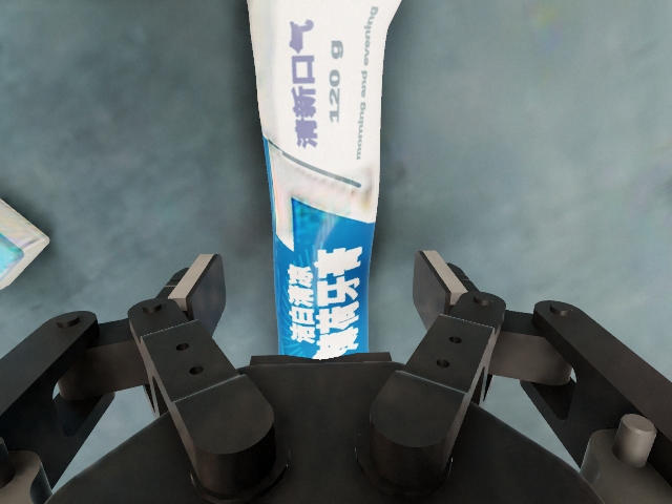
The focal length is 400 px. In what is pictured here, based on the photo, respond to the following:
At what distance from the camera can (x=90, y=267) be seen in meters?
0.175

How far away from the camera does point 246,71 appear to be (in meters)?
0.150

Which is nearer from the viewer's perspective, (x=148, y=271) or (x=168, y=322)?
(x=168, y=322)

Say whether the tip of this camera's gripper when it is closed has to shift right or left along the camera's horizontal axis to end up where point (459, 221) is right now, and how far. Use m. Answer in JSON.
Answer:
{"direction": "right", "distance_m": 0.060}

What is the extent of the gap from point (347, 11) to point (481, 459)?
0.122 meters

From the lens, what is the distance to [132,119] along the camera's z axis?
0.154 meters

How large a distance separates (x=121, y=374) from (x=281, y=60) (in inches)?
3.96

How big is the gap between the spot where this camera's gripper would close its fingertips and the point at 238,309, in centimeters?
5.3

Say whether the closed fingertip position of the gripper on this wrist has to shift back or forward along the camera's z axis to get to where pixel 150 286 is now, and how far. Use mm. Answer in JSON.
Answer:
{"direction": "forward", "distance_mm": 25}

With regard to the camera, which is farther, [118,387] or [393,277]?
[393,277]

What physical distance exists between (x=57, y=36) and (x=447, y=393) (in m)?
0.173

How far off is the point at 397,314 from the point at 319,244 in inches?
2.75

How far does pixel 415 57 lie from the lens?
15.1 cm

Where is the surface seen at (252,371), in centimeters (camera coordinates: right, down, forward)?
(-1.7, 2.5, 8.3)

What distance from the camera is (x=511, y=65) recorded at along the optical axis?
0.153 meters

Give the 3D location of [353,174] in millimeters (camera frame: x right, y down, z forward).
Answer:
(6, -26, 134)

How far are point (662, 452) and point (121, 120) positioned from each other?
0.598ft

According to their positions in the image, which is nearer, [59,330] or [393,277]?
[59,330]

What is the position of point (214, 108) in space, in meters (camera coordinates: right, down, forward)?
(-0.046, -0.055, 0.154)

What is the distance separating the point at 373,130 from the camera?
135 mm

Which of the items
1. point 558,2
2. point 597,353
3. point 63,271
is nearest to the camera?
point 597,353

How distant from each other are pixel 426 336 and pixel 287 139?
0.261ft

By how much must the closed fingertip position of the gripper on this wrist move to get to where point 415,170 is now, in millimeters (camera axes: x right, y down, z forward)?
(39, -42, 11)

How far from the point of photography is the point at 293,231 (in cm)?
14.0

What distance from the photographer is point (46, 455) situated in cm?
8.2

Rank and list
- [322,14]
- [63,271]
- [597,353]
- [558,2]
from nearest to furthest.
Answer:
[597,353] < [322,14] < [558,2] < [63,271]

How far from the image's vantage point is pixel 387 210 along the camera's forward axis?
0.172m
